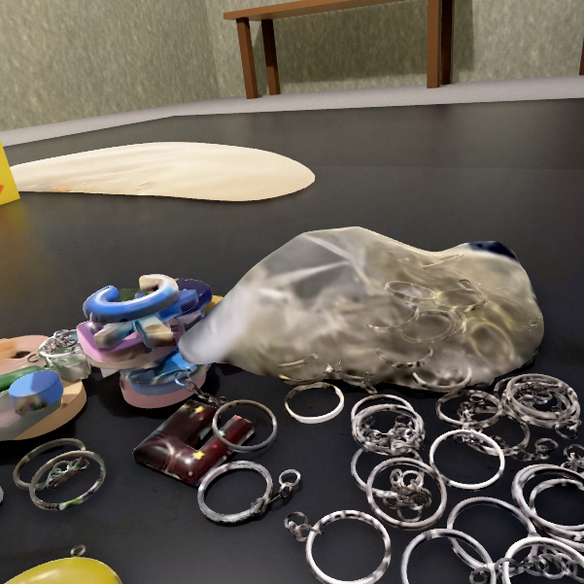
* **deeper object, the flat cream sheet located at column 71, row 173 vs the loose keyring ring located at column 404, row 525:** The flat cream sheet
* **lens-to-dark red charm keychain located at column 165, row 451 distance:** 205 mm
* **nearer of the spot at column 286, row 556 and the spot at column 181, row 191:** The spot at column 286, row 556
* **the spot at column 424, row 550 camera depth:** 157 mm
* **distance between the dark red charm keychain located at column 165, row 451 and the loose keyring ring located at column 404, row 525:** 100 mm
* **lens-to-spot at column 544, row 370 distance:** 234 mm
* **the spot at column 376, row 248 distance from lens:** 291 mm
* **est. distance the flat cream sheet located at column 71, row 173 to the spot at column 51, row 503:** 791 mm
